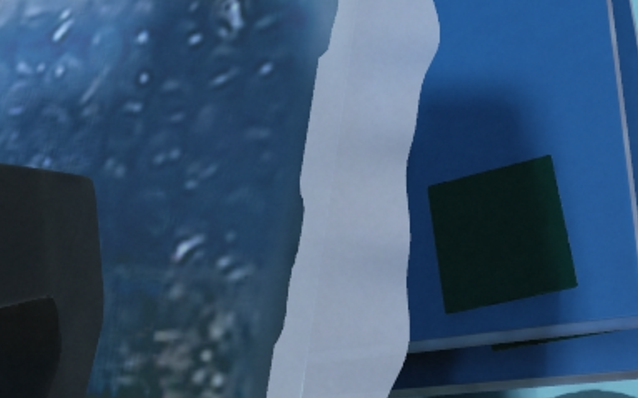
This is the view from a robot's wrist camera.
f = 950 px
### the camera and point (182,0) less than 10 centimeters apart?
No.

### Find the depth of point (498,162). Answer in cm.
Point (498,162) is at a depth of 17.1 centimeters.

### How far does point (508,273) lie from the point of view of this shot (cm)?
In camera coordinates, point (508,273) has a depth of 16.2 centimeters.

### Checking: how far is point (537,92) from my camera right now (cm)?
Point (537,92) is at a depth of 17.2 centimeters.

### Compute the depth of point (149,75) in camera coordinates. Answer in cm.
The z-distance from the camera to point (149,75) is 19.5 centimeters.

